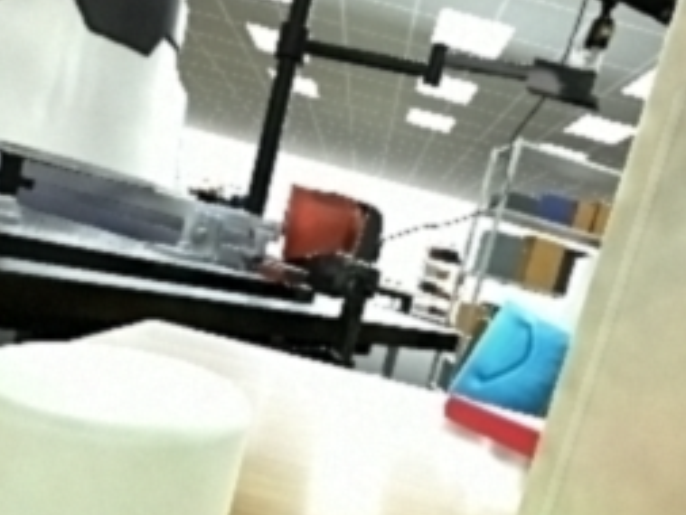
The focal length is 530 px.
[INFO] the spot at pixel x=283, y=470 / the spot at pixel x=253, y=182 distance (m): 0.662
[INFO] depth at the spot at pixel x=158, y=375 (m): 0.070
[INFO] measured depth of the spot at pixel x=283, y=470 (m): 0.110
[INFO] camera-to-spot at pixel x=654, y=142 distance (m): 0.069
